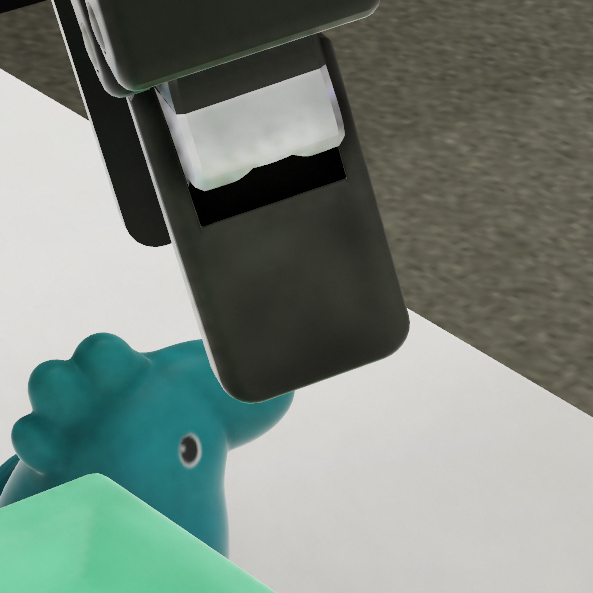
Q: Answer this for the image: the spot at pixel [240, 491] closer to the camera than the spot at pixel [407, 78]?
A: yes
Q: Answer this for the image: the spot at pixel [115, 352] closer to the camera than the spot at pixel [523, 553]?
A: yes
Q: Find the real distance, not the image one, between the spot at pixel [115, 352] and the spot at pixel [240, 491]. Measure in mm.
A: 104 millimeters
Q: How far does the spot at pixel [478, 399] lie from the point of view of this shot, in mm?
A: 730 millimeters
Q: please estimate depth for the spot at pixel [104, 262]
Measure in mm.
A: 762 millimeters
Q: the depth at the spot at pixel [143, 269], in mm?
A: 762 millimeters
